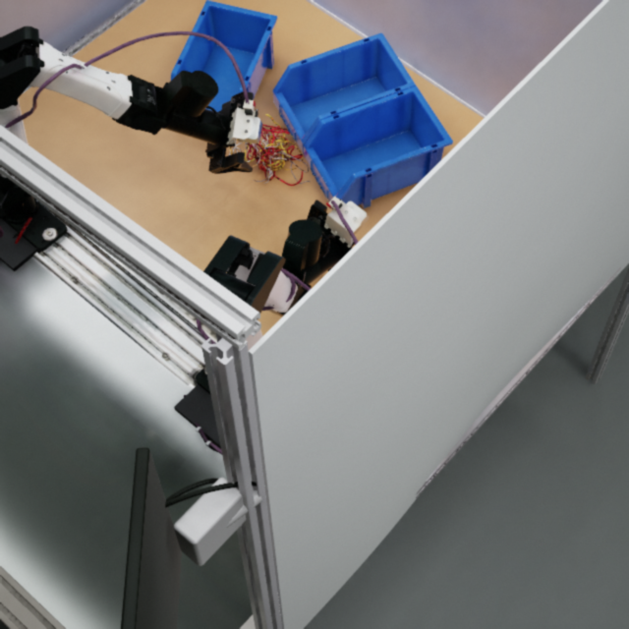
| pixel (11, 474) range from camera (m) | 2.06 |
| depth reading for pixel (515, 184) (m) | 1.45 |
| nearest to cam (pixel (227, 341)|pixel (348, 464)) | pixel (227, 341) |
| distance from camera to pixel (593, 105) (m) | 1.52 |
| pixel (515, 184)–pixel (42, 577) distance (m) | 1.04 |
